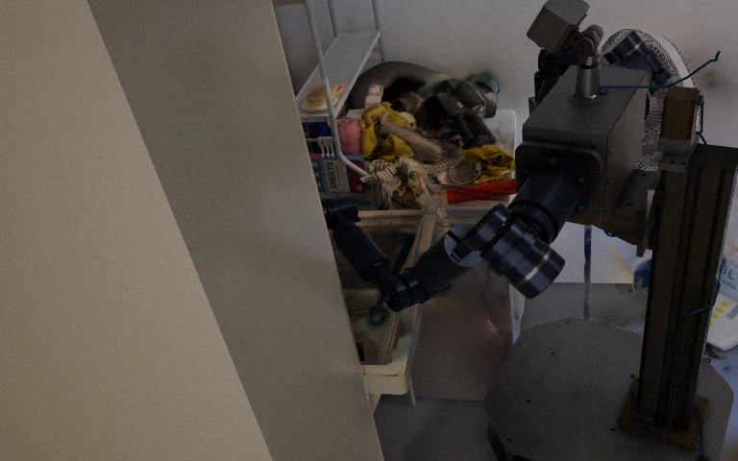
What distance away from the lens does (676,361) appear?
1.50 metres

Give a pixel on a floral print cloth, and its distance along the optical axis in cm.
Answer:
(412, 188), 184.7 cm

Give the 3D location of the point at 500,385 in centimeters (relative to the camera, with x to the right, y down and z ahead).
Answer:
(37.7, 44.6, 190.9)

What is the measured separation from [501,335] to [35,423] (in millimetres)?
1491

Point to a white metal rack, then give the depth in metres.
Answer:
(339, 75), 1.999 metres

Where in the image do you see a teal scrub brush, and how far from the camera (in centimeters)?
[374, 312], 183.8 centimeters

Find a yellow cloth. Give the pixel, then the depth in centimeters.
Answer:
(364,124), 191.0 centimeters

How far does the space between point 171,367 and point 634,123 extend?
1049mm

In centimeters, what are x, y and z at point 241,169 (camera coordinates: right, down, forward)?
(-15.8, -7.6, 82.7)

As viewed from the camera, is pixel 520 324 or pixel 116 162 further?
pixel 520 324

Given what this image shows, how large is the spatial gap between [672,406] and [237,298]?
3.989 ft

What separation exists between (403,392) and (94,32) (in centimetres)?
100.7

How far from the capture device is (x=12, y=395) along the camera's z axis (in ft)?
3.13

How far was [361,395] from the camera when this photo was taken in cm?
134.8

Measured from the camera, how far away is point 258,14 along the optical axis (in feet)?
2.88

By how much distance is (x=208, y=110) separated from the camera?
0.75 metres

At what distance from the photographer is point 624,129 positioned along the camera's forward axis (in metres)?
1.31

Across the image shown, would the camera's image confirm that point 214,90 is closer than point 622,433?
Yes

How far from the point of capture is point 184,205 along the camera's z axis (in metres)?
0.70

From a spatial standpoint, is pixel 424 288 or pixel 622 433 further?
pixel 622 433

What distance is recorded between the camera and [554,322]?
2073mm

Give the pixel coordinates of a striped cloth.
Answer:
[378,174]
